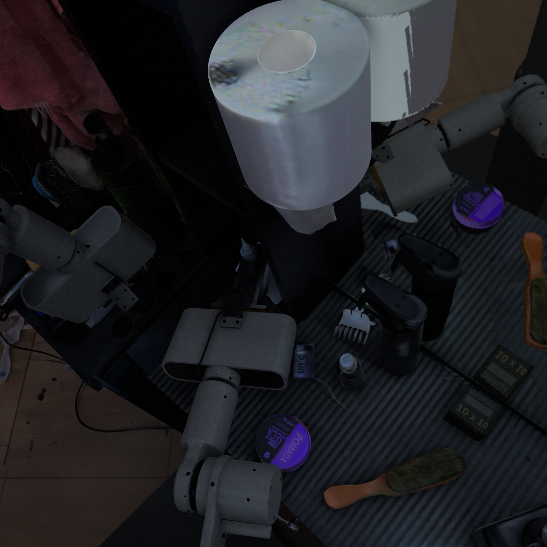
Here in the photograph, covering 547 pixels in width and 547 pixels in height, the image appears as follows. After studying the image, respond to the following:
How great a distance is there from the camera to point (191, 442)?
58.1 centimetres

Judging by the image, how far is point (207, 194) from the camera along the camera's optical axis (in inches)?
30.91

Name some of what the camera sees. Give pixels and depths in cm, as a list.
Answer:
- white paper roll (272, 108): 32.7 cm
- wooden bristle brush (438, 471): 66.5 cm
- white clipper guard (353, 321): 80.3 cm
- black hairbrush (64, 190): 101.1 cm

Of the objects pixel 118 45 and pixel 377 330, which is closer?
pixel 118 45

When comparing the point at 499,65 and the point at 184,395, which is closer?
the point at 499,65

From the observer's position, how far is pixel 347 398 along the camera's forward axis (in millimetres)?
761

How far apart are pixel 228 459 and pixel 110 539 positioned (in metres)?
1.003

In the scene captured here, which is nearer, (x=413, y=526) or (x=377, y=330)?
(x=413, y=526)

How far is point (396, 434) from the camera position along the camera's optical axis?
72.6cm

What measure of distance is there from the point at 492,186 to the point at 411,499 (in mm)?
469

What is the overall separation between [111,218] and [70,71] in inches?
13.30

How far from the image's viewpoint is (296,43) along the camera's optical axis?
14.28 inches

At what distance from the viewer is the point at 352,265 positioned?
71.0 centimetres

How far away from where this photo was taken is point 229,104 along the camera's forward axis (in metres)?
0.337

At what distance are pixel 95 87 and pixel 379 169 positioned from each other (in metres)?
0.602

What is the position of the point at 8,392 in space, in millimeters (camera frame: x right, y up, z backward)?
(-972, -439, -1920)

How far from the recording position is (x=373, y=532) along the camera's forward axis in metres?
0.677

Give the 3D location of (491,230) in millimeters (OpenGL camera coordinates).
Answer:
(180, 35, -431)
